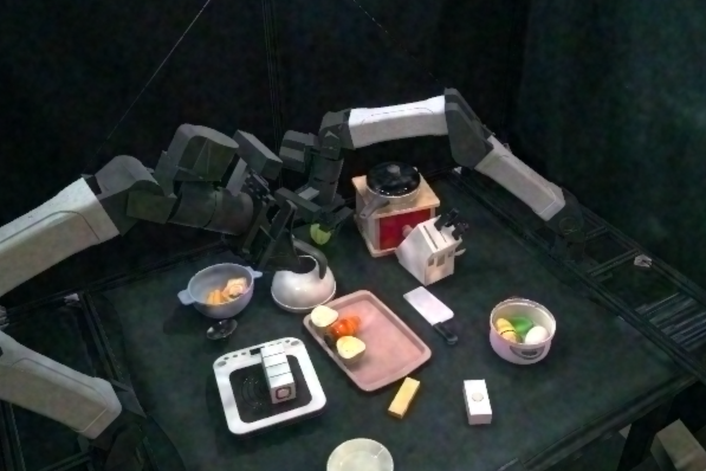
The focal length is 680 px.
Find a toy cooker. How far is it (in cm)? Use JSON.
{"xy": [245, 366], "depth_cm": 113.5}
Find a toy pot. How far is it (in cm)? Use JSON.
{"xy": [516, 304], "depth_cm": 125.6}
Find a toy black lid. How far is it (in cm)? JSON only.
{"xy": [386, 174], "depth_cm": 140.7}
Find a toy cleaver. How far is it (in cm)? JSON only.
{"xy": [428, 305], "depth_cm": 131.2}
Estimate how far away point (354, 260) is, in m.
1.423
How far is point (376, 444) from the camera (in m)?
1.044
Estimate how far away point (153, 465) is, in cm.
99.4
